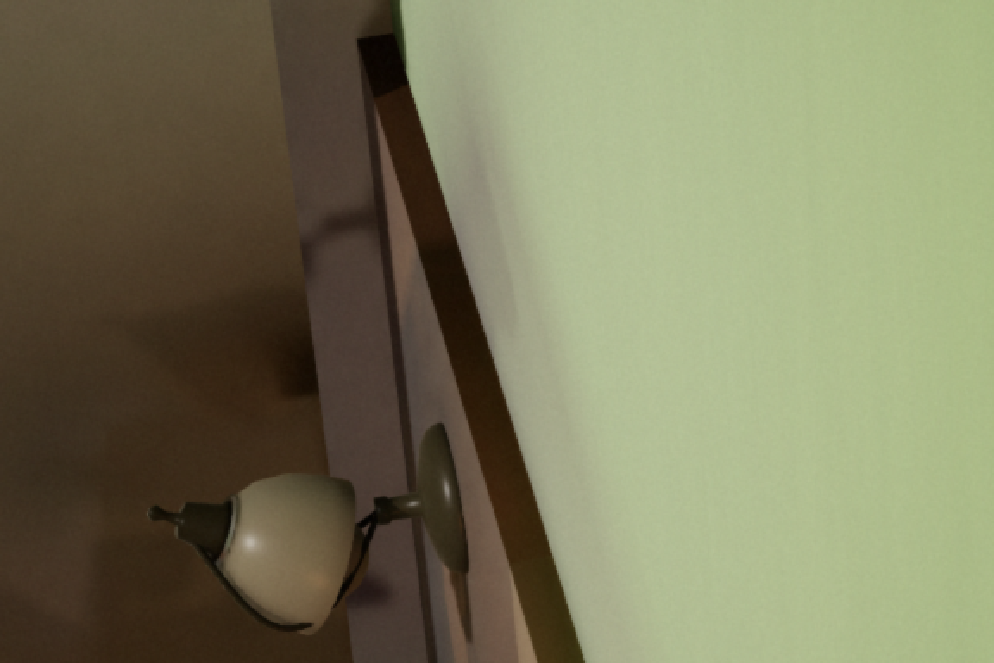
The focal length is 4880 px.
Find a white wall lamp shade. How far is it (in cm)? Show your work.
Location: (313, 537)
Opposite edges: (219, 583), (324, 474)
Apparent size = √((324 − 219)² + (583 − 474)²) = 151 px
Actual size ≈ 10.6 cm
Depth = focal length × actual size ÷ apparent size = 4880 × 10.6 ÷ 151 = 342.6 cm
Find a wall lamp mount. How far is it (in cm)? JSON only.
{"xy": [434, 511], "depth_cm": 337.9}
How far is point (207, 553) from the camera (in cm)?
339.5
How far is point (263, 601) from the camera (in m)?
3.374
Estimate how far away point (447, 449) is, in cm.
337.6
